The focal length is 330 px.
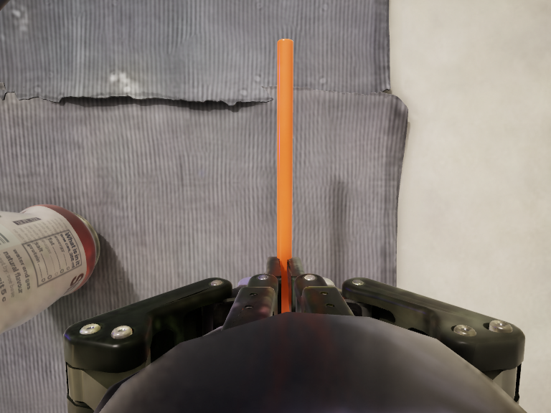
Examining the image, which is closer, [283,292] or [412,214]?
[283,292]

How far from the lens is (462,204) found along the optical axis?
247 mm

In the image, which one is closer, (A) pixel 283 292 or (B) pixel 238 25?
(A) pixel 283 292

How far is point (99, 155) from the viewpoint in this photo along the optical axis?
0.787 feet

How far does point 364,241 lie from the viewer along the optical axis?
0.811 ft

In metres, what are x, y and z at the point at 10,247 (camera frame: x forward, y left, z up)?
(0.164, 0.130, -0.020)

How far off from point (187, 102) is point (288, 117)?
10.3 centimetres

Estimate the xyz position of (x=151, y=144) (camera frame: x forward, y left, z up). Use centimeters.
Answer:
(23.9, 8.9, 4.4)

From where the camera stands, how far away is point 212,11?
229 mm

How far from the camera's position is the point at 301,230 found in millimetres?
246

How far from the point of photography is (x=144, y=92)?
0.759ft

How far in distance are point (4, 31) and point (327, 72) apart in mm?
225

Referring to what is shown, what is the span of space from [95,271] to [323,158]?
0.621 feet

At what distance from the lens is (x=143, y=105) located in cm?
23.6

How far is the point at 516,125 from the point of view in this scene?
0.789ft

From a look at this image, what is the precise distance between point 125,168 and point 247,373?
23.6cm

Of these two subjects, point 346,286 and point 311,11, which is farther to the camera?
point 311,11
